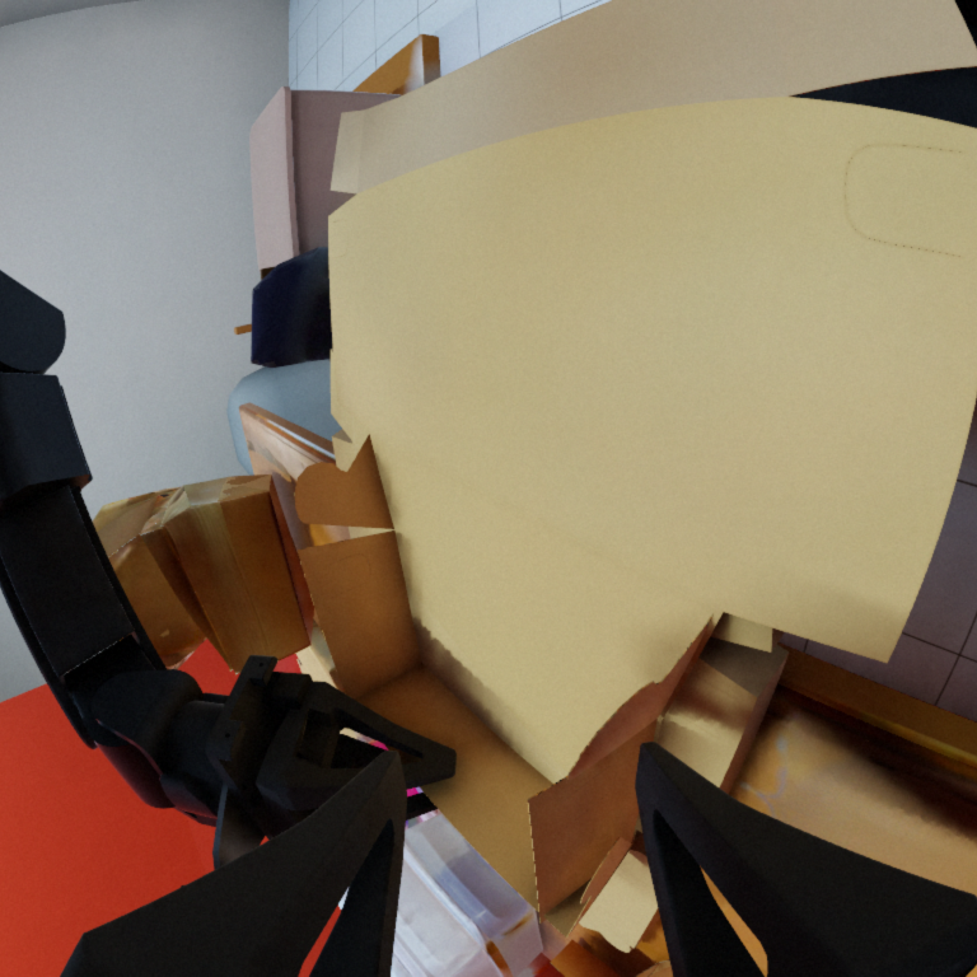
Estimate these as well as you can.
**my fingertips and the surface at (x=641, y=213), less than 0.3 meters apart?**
yes

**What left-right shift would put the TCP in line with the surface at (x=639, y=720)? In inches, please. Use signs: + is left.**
-1.2

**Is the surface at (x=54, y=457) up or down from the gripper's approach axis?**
up

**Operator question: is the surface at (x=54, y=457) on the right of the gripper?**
no

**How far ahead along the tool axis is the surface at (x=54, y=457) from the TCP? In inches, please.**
6.2

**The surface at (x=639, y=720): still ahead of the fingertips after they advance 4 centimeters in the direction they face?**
no

